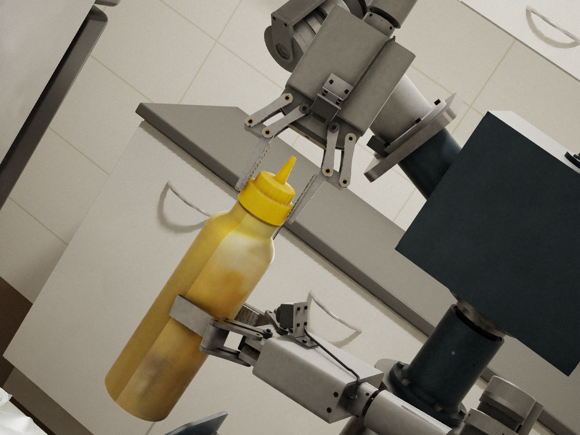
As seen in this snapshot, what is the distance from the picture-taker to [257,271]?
4.240 ft

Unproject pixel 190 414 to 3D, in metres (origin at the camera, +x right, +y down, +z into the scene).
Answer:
(-0.245, 0.486, 3.192)

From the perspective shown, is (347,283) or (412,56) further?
(347,283)

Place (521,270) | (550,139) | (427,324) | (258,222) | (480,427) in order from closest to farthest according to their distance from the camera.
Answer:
1. (480,427)
2. (258,222)
3. (521,270)
4. (550,139)
5. (427,324)

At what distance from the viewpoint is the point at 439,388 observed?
5.612 feet

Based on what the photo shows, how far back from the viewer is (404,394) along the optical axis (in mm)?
1712

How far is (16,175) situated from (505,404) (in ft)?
2.70

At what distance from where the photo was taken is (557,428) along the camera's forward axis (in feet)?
9.32

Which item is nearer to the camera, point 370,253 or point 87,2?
point 87,2

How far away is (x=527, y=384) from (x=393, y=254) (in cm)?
51.5

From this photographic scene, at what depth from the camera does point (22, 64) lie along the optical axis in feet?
4.88

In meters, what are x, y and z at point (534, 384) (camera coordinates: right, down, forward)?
(0.561, 0.382, 2.971)

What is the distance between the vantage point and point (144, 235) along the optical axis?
320.9 centimetres

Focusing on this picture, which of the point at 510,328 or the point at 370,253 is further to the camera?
the point at 370,253

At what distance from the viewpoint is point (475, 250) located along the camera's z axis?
64.63 inches

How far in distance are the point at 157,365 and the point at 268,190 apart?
0.21 meters

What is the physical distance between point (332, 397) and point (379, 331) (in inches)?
70.55

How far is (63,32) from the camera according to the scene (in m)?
1.52

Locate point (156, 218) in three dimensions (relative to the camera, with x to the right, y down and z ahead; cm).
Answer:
(-32.9, 0.3, 319.4)

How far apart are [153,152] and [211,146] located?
0.470 ft

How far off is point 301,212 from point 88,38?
149.7cm

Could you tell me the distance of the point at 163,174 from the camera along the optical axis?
318.0cm

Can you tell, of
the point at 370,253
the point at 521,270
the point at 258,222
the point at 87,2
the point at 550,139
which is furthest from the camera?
the point at 370,253
